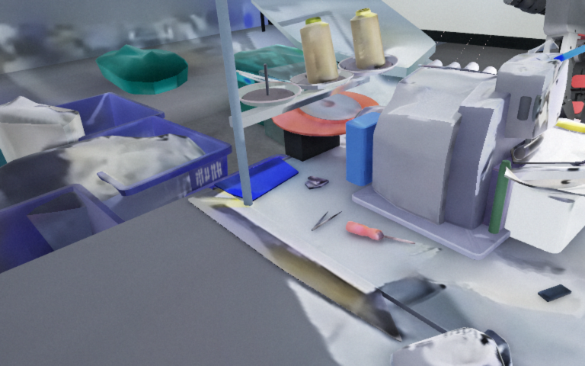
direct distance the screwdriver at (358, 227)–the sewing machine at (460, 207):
6in.
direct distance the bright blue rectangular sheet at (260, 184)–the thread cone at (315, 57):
11in.
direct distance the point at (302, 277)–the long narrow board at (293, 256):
2in.
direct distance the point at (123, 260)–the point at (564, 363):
25in.
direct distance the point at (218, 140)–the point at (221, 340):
60in.
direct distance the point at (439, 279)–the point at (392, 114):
11in.
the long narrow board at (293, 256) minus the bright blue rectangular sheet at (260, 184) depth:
-9in.
